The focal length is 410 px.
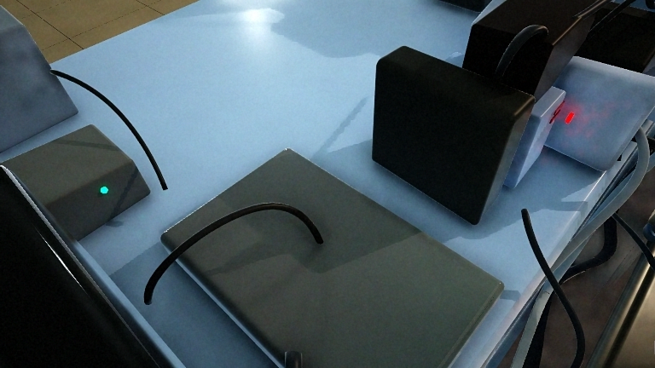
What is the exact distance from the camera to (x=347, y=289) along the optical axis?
21.7 centimetres

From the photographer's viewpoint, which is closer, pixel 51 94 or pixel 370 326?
pixel 370 326

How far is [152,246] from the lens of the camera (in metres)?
0.270

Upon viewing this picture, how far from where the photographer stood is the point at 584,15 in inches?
9.08

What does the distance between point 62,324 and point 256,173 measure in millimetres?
165

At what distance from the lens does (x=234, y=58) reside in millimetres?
419

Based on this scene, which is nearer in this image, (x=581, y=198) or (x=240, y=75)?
(x=581, y=198)

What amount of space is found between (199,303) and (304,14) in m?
0.359

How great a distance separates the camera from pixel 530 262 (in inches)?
9.75

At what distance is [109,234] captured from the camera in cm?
27.8

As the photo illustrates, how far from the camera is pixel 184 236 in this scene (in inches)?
9.64

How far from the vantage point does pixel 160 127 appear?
351 millimetres

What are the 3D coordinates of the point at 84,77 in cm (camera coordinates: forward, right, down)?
(40.9, -24.2, -10.6)

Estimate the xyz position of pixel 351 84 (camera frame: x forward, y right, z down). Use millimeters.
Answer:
(378, 22, -92)

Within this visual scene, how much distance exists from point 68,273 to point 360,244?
0.144 meters

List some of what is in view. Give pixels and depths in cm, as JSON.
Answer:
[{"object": "black charger", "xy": [424, 116], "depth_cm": 24.4}]

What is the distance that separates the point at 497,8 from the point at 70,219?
0.295 meters

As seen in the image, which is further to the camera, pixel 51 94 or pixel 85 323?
pixel 51 94
